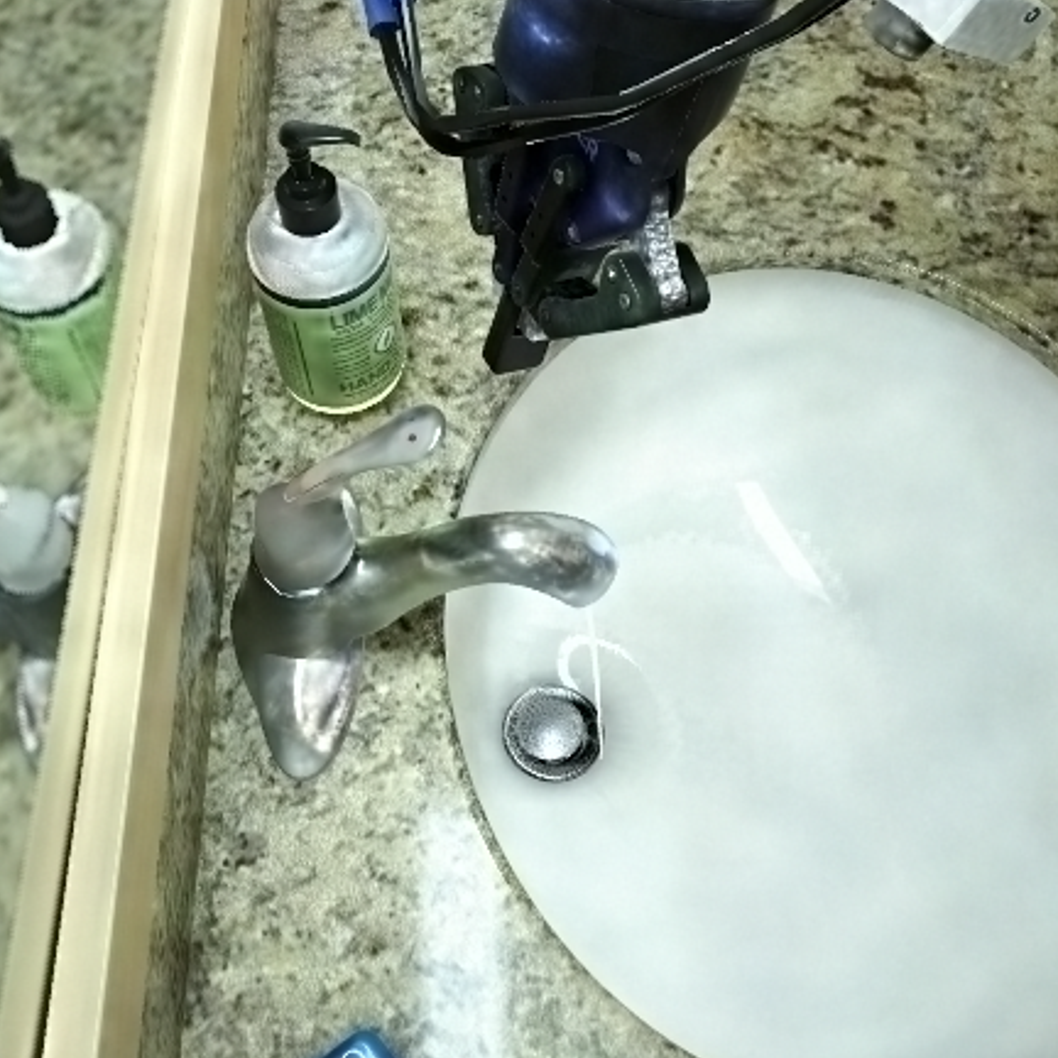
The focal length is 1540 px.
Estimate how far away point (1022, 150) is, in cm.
83.9
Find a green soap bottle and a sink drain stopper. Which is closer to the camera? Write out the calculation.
Green soap bottle: pixel (322, 358), depth ~ 75.4 cm
Sink drain stopper: pixel (549, 735), depth ~ 84.5 cm
Depths: 75.4 < 84.5
Answer: green soap bottle
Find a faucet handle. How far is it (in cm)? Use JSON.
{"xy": [287, 513], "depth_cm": 65.5}
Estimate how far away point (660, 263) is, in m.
0.462
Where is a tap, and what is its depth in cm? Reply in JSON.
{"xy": [314, 633], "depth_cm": 69.8}
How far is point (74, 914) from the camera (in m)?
0.532
